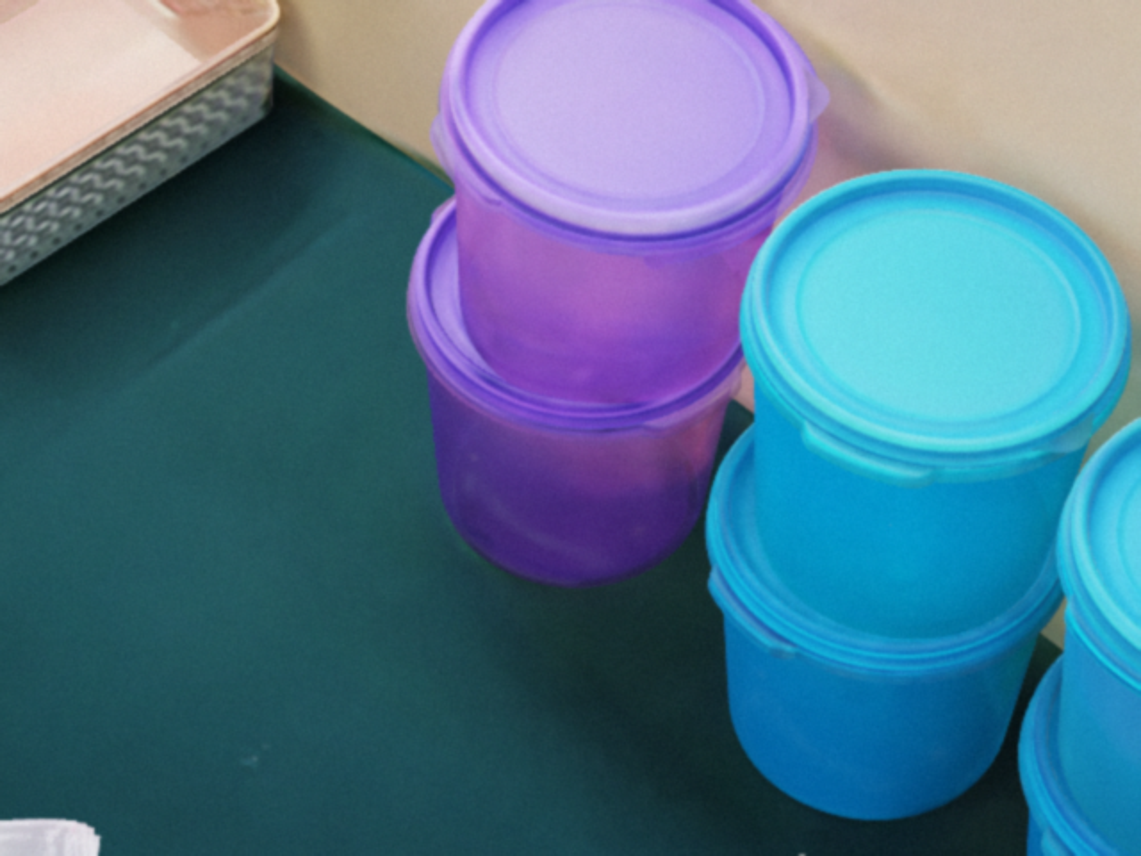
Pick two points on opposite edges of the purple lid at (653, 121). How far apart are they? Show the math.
True span ~ 20.6 cm
Edges: (445, 121), (812, 121)
Span in the image = 812 - 445 = 367 px
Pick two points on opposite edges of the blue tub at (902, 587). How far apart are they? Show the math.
True span ~ 17.9 cm
Edges: (754, 443), (1042, 565)
Span in the image = sqrt((1042 - 754)**2 + (565 - 443)**2) = 313 px
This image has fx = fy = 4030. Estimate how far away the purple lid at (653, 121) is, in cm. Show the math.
Depth = focal length * true span / span in the image = 4030 * 20.6 / 367 = 226.2 cm
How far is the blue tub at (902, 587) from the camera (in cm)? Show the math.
Depth = focal length * true span / span in the image = 4030 * 17.9 / 313 = 230.5 cm
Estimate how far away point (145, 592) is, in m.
2.510
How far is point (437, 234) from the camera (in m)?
2.438
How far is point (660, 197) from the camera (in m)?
2.232
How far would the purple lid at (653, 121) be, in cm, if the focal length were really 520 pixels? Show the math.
Depth = focal length * true span / span in the image = 520 * 20.6 / 367 = 29.2 cm
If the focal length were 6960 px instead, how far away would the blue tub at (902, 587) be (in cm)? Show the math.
Depth = focal length * true span / span in the image = 6960 * 17.9 / 313 = 398.0 cm
